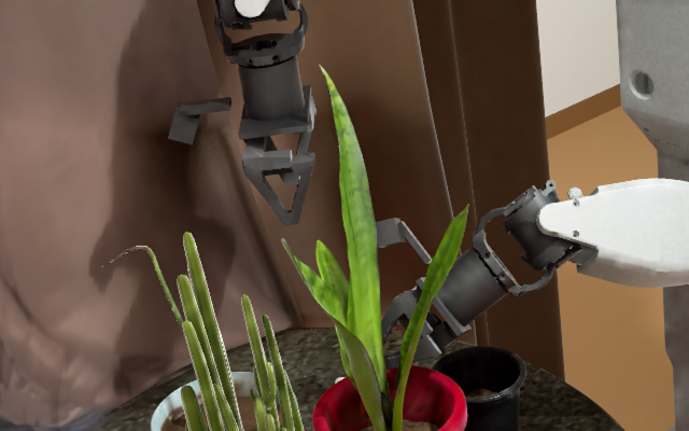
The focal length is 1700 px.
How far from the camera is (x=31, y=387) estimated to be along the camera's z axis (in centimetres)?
177.8

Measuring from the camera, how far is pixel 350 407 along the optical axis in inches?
64.75

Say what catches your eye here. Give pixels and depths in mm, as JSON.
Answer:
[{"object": "green snake plant", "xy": [331, 292], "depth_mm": 1522}]

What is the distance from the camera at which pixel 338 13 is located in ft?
5.803

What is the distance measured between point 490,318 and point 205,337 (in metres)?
1.152

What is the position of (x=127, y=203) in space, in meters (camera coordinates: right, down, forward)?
(-0.226, -0.013, 1.776)

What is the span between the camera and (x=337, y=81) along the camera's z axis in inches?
70.86

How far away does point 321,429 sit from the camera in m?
1.576

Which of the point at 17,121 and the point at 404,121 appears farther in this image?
the point at 404,121

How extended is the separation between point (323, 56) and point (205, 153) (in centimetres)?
16.4

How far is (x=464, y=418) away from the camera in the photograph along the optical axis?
1574 millimetres

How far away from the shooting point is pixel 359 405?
5.415ft

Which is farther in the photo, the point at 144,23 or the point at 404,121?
the point at 404,121

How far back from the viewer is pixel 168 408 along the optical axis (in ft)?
5.495

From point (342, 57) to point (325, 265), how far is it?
0.295m

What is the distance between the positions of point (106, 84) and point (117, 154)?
0.263ft

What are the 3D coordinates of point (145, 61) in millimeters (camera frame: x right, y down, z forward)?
(-202, -156, 1731)

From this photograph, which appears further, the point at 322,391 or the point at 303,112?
the point at 322,391
